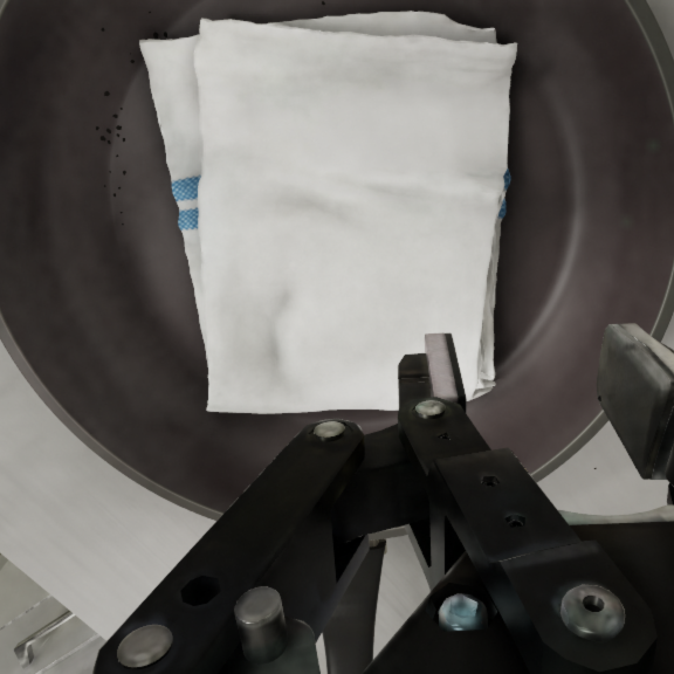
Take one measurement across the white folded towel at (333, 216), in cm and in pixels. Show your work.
Actual size ≈ 18.7 cm
Edge pixels: (327, 16), (340, 409)
Apparent size = sqrt((340 - 327)^2 + (409 - 16)^2) = 393 px
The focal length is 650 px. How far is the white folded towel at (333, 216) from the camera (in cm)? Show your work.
Depth = focal length * actual size / apparent size = 650 * 18.7 / 393 = 30.9 cm
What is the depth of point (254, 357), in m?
0.33
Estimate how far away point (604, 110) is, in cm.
29.9
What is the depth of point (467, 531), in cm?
8.4
